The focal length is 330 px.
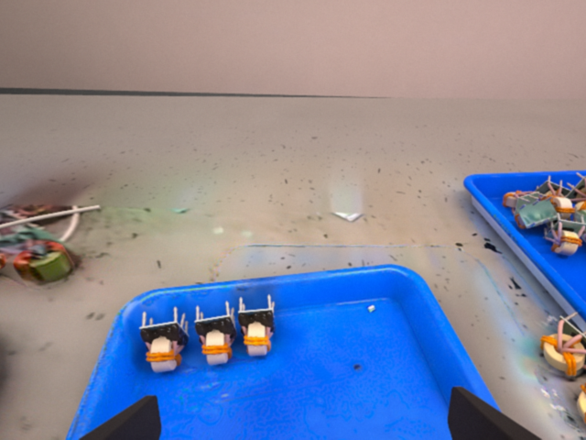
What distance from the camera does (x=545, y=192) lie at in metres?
0.41

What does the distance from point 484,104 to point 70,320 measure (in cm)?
87.7

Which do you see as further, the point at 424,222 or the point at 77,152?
the point at 77,152

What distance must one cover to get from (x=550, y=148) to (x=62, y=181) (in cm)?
79.4

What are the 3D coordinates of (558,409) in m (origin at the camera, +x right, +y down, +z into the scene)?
(0.185, 0.132, 0.216)

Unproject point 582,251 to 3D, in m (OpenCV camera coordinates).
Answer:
(0.315, 0.034, 0.336)

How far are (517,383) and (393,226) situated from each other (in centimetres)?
19.7

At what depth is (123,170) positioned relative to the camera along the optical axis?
52.2 cm

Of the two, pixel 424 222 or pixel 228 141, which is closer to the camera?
pixel 424 222

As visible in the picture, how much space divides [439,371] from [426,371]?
1.3cm

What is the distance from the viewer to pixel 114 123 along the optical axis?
27.11 inches

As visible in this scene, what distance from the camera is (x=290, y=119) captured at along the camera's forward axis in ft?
2.27

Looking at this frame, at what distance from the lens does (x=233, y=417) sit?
0.22m

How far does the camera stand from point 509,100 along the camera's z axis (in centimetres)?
78.5

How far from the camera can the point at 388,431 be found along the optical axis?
8.22 inches

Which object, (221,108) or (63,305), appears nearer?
(63,305)

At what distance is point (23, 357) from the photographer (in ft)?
0.89

